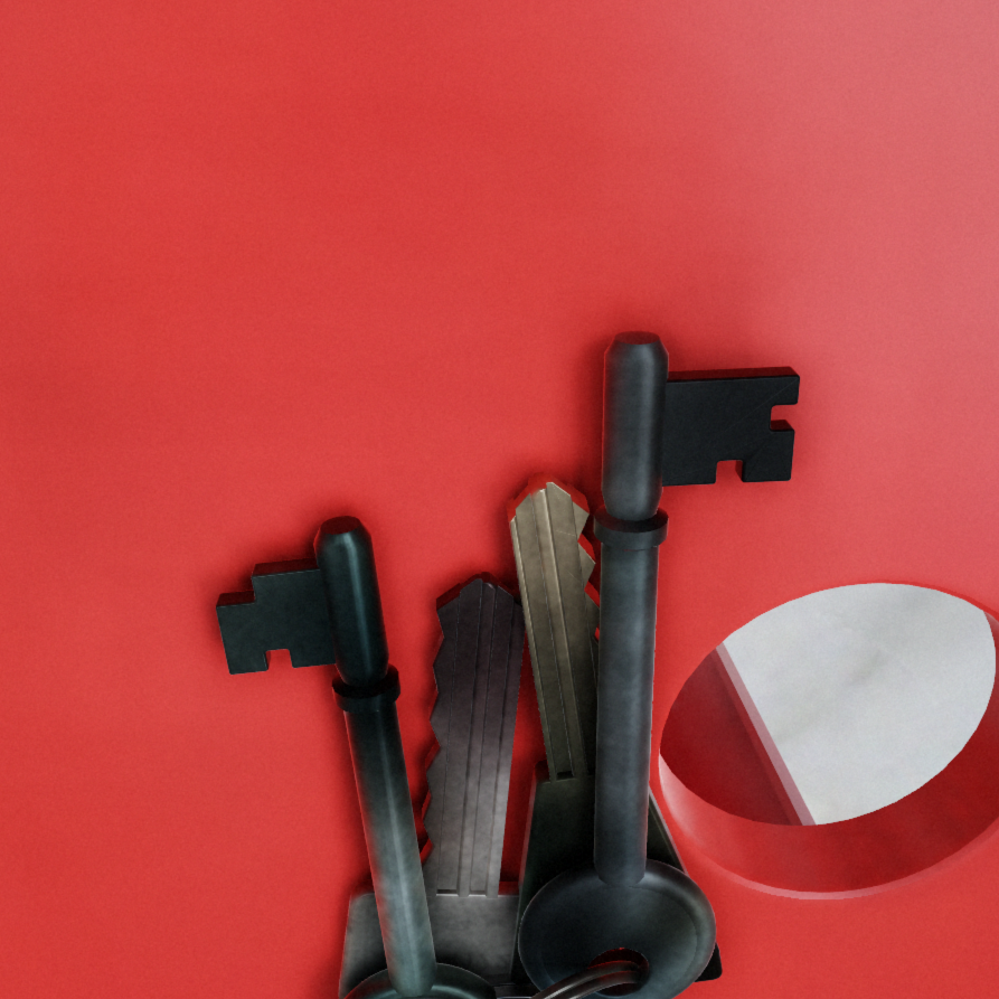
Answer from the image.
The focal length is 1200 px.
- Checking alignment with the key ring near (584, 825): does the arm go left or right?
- Right for the key ring near (584, 825).
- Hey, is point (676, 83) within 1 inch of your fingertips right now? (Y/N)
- N
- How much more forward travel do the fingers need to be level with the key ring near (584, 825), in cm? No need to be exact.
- It's 2 centimetres.
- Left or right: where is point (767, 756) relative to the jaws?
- The answer is right.
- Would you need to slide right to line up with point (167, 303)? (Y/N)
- N
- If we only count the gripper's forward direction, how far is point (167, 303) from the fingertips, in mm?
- 25 millimetres or so.
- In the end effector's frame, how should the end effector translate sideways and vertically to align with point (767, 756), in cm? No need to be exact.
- Shift 10 centimetres right and 20 centimetres down.
